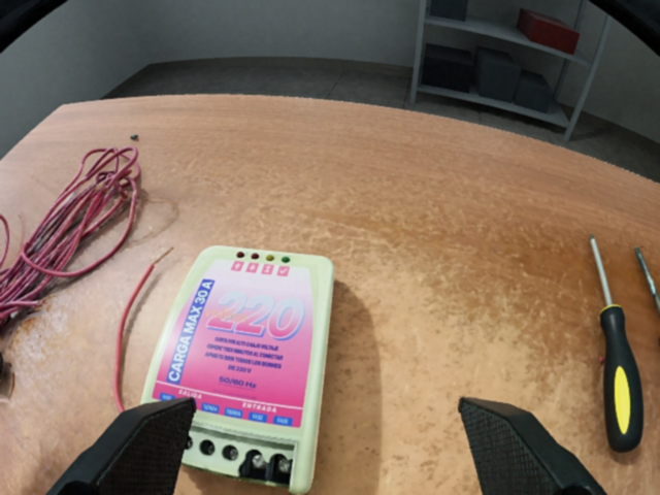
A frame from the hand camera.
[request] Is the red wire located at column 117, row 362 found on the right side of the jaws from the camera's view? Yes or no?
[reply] no
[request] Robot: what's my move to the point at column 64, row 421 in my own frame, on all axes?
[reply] left: 0.154 metres, down: 0.058 metres and forward: 0.033 metres
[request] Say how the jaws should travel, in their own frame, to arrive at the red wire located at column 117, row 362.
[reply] left: 0.119 metres, down: 0.026 metres and forward: 0.061 metres
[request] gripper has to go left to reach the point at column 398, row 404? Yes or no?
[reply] no
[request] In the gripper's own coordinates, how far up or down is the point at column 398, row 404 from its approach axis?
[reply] down: 0.035 metres
